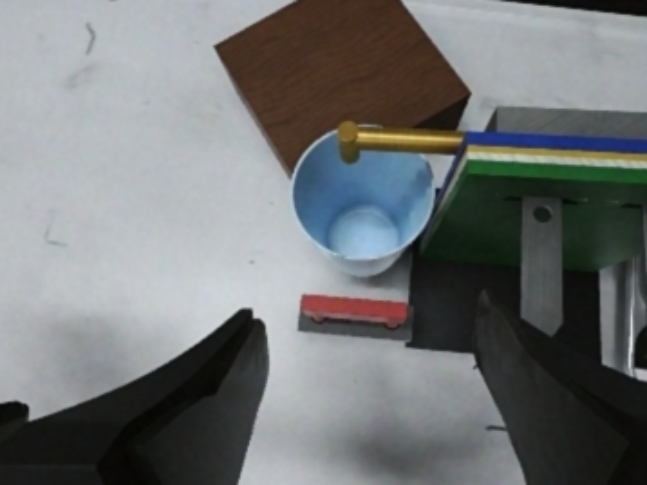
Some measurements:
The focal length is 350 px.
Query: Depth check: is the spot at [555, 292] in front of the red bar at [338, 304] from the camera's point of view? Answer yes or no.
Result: Yes
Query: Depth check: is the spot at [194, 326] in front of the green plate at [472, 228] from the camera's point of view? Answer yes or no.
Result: No
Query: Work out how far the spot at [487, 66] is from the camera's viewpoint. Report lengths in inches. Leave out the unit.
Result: 11.7
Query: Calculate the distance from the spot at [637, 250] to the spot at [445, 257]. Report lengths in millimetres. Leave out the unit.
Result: 105
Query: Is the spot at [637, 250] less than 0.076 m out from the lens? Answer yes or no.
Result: No
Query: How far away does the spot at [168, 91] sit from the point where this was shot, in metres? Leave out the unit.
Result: 0.329
